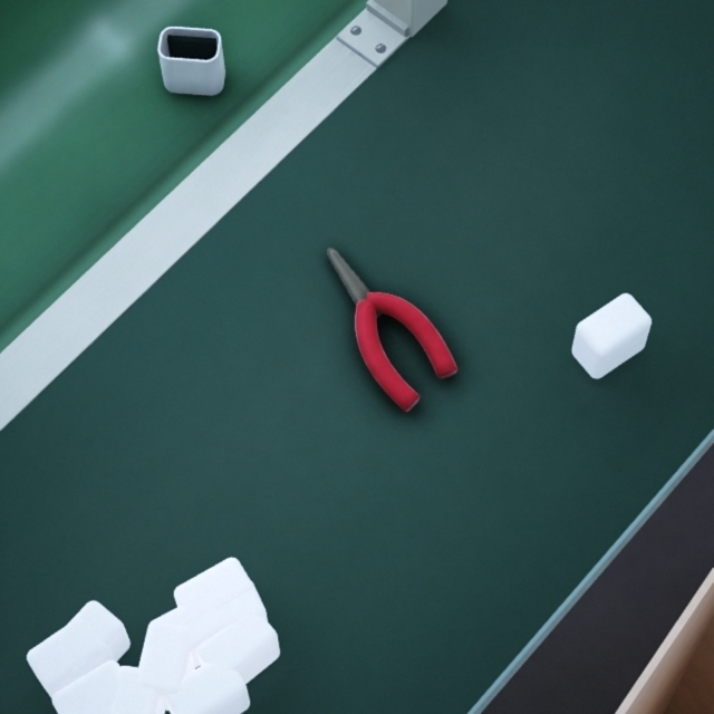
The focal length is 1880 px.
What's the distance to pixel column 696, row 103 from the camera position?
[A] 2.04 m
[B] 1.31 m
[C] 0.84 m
B
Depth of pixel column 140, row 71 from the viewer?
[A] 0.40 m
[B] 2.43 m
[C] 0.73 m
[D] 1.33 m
D
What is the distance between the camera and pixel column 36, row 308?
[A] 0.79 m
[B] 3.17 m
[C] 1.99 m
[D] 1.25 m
D
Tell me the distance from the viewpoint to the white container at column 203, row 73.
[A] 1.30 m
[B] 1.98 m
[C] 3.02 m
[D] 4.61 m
A
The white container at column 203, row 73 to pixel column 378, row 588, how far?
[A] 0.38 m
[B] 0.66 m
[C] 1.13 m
A
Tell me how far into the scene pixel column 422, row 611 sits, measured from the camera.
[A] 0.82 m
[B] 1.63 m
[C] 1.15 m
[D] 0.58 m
C
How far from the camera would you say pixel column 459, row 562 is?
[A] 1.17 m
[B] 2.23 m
A
